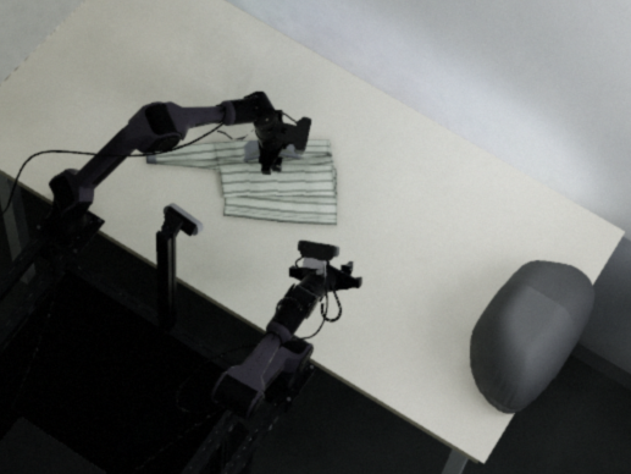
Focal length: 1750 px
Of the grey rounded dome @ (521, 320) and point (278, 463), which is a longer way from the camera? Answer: point (278, 463)
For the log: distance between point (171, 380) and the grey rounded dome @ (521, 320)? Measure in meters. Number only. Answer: 0.8
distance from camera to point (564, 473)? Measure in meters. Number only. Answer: 4.7
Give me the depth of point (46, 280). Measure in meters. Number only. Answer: 4.0
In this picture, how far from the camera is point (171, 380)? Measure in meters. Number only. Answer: 4.0
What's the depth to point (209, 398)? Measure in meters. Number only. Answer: 4.0
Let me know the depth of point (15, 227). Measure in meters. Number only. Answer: 4.5
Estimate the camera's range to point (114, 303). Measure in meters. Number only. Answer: 4.1
